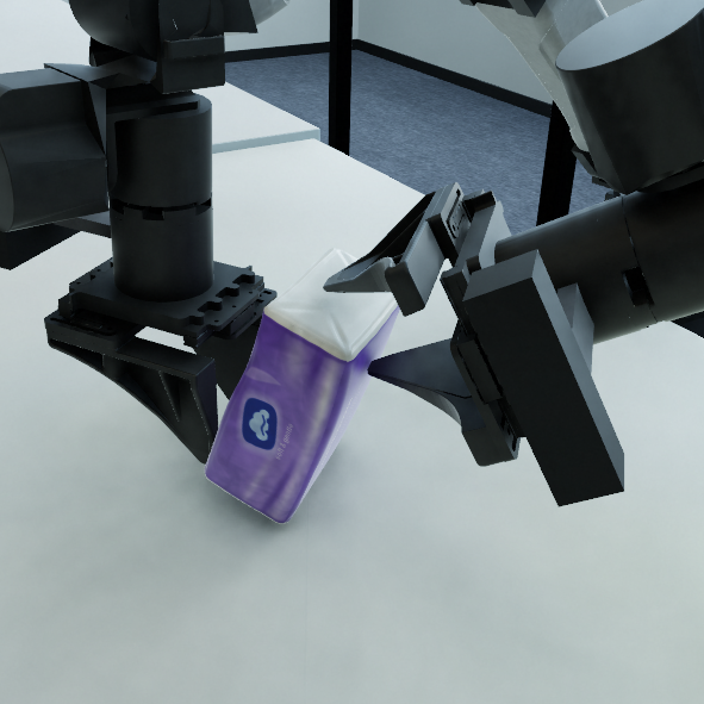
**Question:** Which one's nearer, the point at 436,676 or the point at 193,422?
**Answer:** the point at 436,676

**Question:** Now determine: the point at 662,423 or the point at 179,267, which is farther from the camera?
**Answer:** the point at 662,423

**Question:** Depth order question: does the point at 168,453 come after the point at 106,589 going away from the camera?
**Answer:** yes

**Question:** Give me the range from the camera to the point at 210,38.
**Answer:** 44.9 cm

